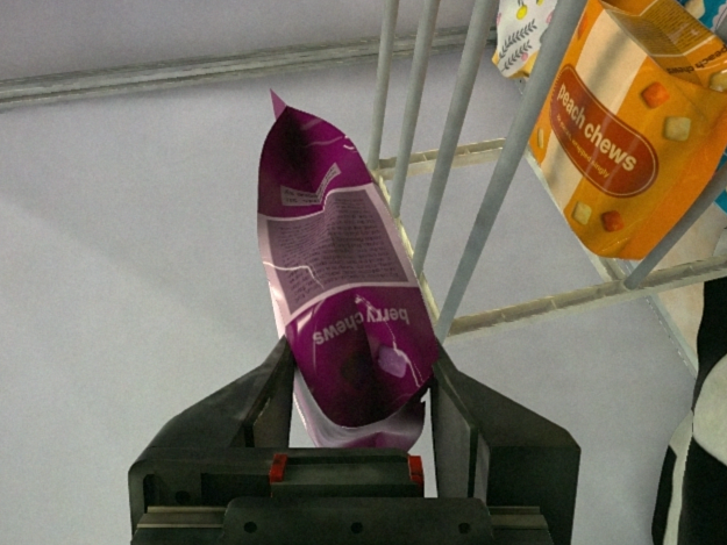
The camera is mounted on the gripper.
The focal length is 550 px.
Prompt: Determine the additional camera distance of point (554, 112) over point (165, 479).
Response: 293 millimeters.

Prompt: Quick one: depth of point (581, 502)?
Response: 578 millimeters.

Prompt: Is the distance from the camera to point (119, 117) smaller than the distance from the camera to point (620, 181)?
Response: Nope.

Prompt: How far does point (699, 234) lie from the point of view of this shot?
Response: 604 millimeters.

Prompt: Give the depth of point (714, 67) relative to the camera.
Response: 309 millimeters.

